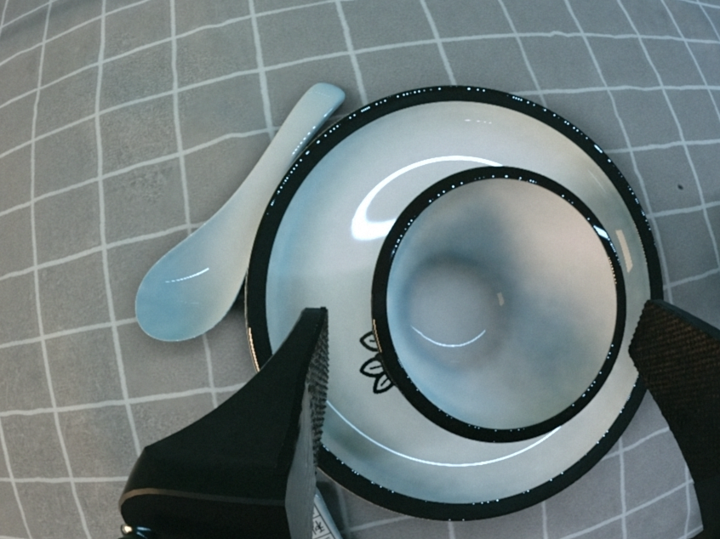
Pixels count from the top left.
1. Determine the distance from the white cup located at (482, 313) to the plain white spoon located at (208, 272). Give it in inches. Answer in a sentence.
Taking depth into account, the white cup located at (482, 313) and the plain white spoon located at (208, 272) are 4.7 inches apart.
2. Determine the distance from the spot at (535, 405) to the spot at (296, 18). Give it in inches. Answer in a sentence.
Taking depth into account, the spot at (535, 405) and the spot at (296, 18) are 8.6 inches apart.
3. Determine the distance from the spot at (11, 201) to the spot at (43, 373). Give it in inches. Answer in a sentence.
Taking depth into account, the spot at (11, 201) and the spot at (43, 373) are 4.0 inches apart.
4. Determine the distance from the spot at (544, 223) to the spot at (502, 144). Give it in inches. Answer in a sentence.
Taking depth into account, the spot at (544, 223) and the spot at (502, 144) are 3.0 inches apart.
